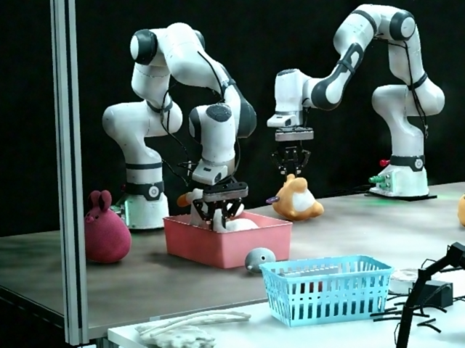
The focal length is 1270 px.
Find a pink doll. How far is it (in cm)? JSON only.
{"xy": [115, 237], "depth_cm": 345.8}
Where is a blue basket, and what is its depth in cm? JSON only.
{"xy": [361, 276], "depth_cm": 281.3}
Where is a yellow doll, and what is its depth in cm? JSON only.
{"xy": [295, 204], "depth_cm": 405.3}
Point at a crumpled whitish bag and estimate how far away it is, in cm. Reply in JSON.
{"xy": [163, 337], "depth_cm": 265.5}
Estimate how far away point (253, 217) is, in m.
3.654
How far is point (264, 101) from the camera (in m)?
4.426
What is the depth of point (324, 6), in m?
4.514
